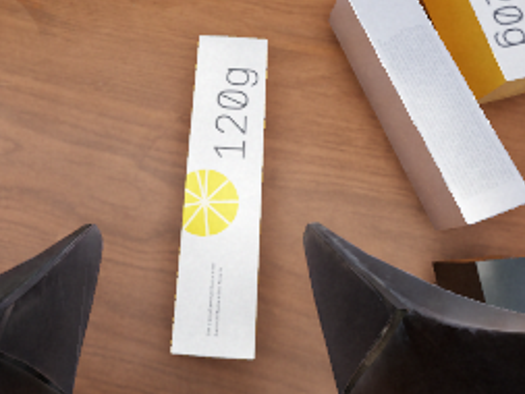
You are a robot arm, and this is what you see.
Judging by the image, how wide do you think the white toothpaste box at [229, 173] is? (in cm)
Roughly 4.3 cm.

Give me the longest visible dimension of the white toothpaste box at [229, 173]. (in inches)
I'd guess 7.2 in.

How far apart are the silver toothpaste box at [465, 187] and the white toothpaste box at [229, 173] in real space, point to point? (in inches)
About 5.3 in apart.

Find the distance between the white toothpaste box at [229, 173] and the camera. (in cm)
About 22.6 cm.

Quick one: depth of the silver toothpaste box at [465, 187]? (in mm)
It's roughly 226 mm from the lens.

